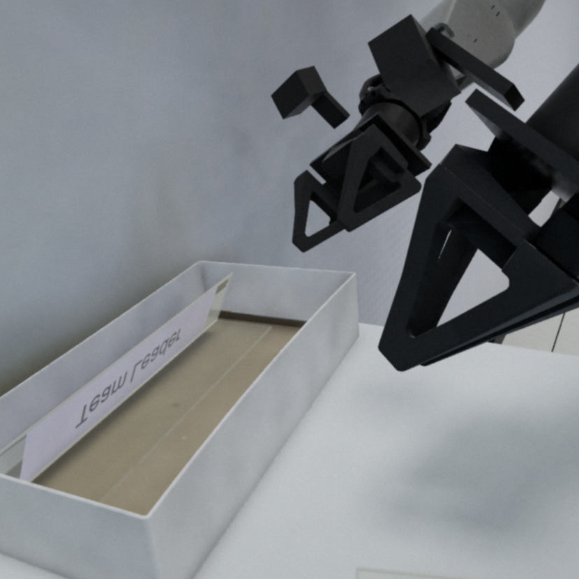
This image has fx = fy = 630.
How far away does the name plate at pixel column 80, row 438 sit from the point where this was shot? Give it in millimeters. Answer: 407
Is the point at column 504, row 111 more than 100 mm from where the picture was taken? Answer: yep
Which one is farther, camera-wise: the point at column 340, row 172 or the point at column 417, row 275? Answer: point at column 340, row 172
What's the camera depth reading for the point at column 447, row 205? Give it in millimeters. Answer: 239
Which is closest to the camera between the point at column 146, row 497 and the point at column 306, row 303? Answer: point at column 146, row 497
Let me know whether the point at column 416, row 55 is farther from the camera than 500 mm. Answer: nope
